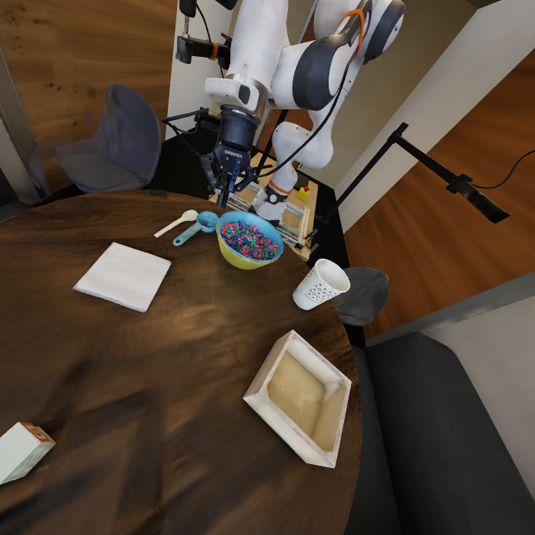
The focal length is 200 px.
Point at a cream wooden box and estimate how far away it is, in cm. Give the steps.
Pixel: (306, 404)
Edges: (278, 434), (337, 368)
Span in the image = √((337 − 278)² + (434 − 368)²) = 89 px
Physical span ≈ 14.4 cm
Distance = focal length × physical span ÷ span in the image = 200 × 14.4 ÷ 89 = 32.4 cm
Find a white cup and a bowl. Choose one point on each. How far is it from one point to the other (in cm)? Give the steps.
White cup: pixel (321, 282), depth ≈ 41.4 cm
Bowl: pixel (249, 219), depth ≈ 54.8 cm
Gap across the image ≈ 21.7 cm
Depth gap = 54.8 − 41.4 = 13.4 cm
Distance = √(gap across the image² + depth gap²) = √(21.7² + 13.4²) = 25.5 cm
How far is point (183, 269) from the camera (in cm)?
44.0
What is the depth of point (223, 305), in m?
0.420
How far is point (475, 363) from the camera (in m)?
1.194
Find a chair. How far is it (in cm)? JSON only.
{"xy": [131, 135], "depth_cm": 165.9}
